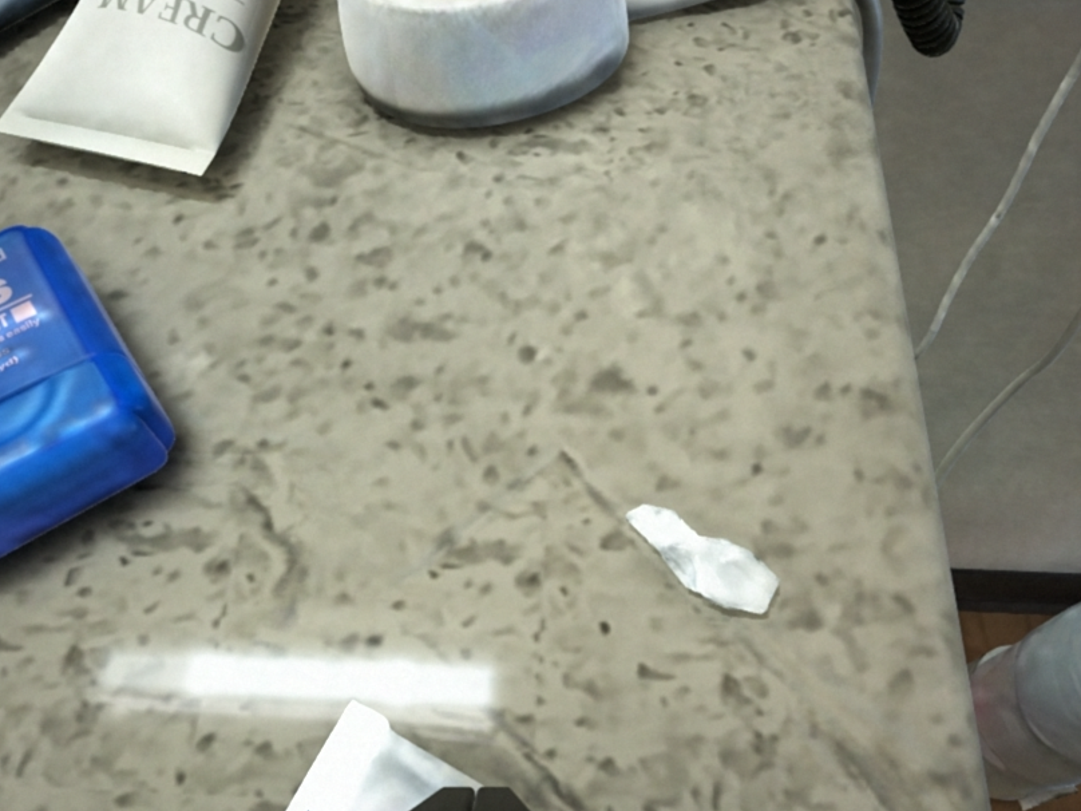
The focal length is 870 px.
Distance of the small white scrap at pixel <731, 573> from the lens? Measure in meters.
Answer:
0.137 meters
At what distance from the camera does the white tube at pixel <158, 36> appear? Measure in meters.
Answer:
0.172 meters
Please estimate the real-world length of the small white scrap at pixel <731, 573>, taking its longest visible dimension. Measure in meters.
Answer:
0.024 meters
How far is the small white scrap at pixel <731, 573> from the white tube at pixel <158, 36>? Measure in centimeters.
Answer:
15.1 centimeters
